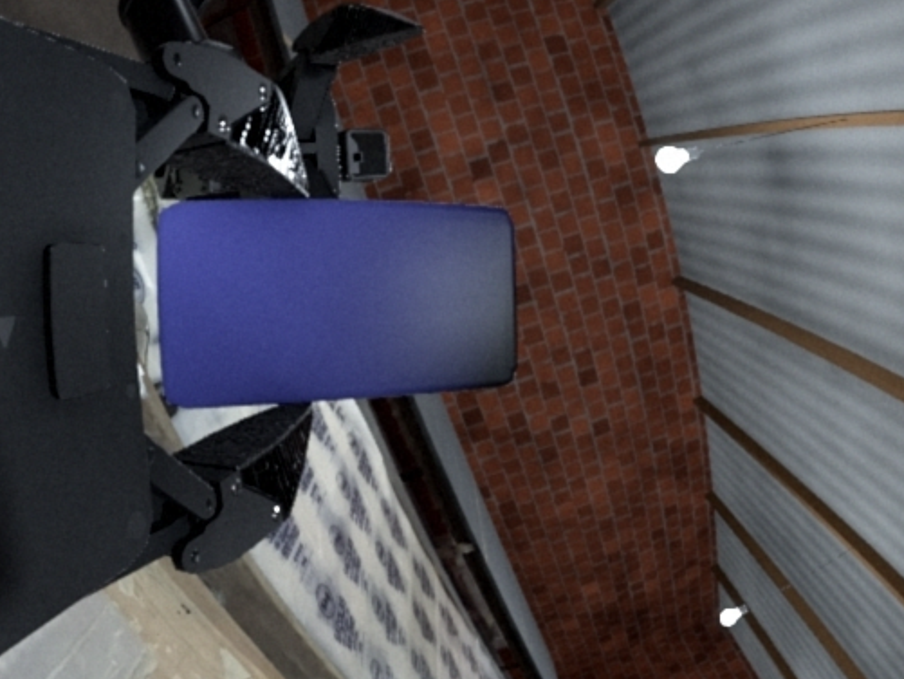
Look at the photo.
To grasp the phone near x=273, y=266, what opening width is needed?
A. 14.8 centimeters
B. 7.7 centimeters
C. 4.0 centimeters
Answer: B. 7.7 centimeters
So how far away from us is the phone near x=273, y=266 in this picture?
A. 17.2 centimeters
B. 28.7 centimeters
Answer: A. 17.2 centimeters
